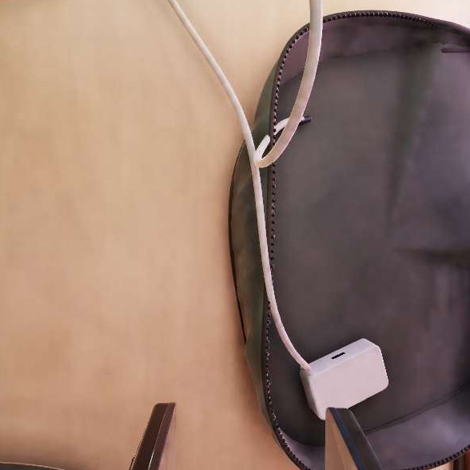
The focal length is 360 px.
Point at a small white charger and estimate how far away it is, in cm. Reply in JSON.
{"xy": [340, 368], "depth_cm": 18.8}
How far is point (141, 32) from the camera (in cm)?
16.8
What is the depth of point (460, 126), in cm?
20.9
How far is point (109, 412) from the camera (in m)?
0.169
